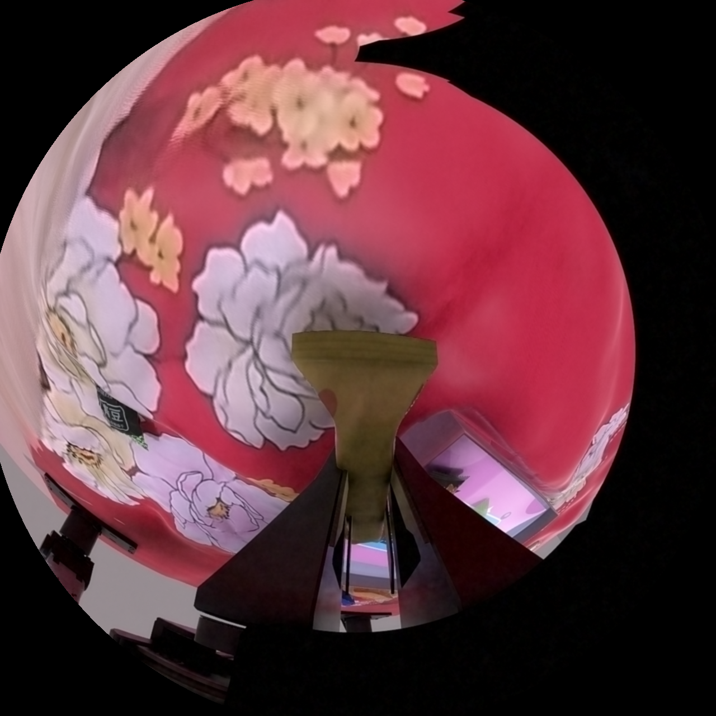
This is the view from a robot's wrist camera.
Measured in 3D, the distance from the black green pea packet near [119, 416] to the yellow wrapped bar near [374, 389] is 16cm.
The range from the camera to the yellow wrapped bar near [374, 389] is 7cm.
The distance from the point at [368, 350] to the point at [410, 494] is 4cm.
